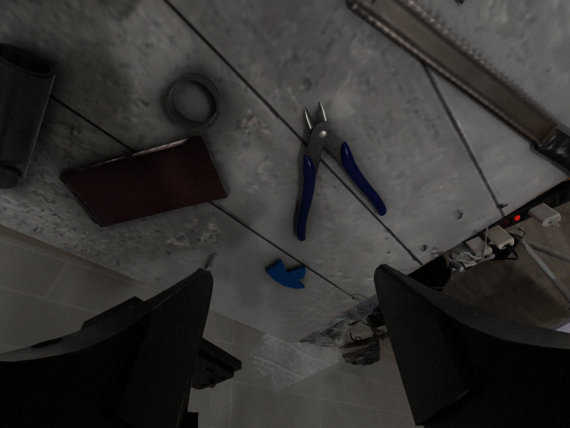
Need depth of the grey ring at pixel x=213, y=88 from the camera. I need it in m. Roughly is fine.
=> The depth is 0.17 metres.
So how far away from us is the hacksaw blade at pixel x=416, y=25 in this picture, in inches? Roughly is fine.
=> I'd say 7 inches.
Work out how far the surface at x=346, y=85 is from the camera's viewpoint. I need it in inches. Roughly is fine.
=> About 7 inches.
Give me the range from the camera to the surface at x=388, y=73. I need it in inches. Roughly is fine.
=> Looks like 7 inches.
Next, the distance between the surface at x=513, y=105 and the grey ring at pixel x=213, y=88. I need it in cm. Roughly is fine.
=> I'd say 22 centimetres.
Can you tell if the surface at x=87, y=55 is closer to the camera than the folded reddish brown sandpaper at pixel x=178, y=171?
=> yes
